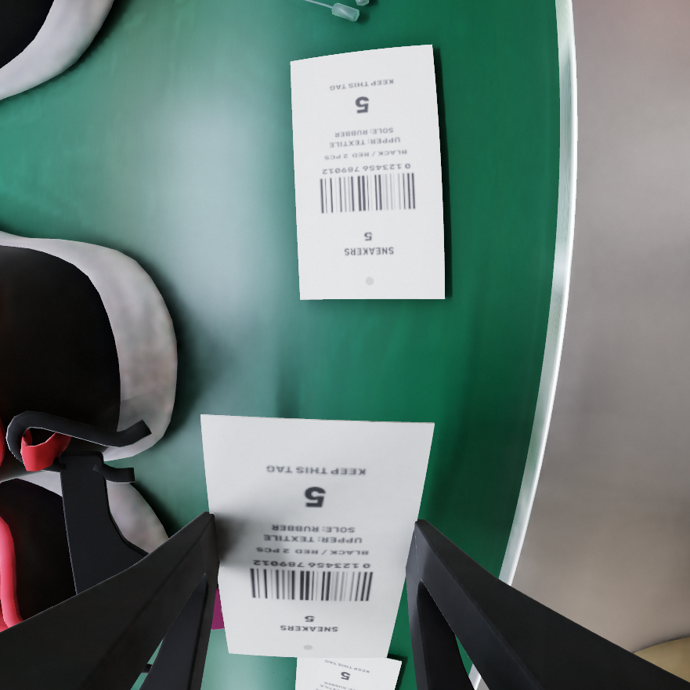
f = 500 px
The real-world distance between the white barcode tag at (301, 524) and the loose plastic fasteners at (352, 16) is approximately 14.8 cm.
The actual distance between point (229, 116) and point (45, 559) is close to 17.5 cm.
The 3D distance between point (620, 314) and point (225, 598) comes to 12.7 cm.
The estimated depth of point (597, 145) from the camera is 11.2 cm.
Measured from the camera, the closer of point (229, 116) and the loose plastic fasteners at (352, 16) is the loose plastic fasteners at (352, 16).
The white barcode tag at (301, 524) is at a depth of 10.3 cm.
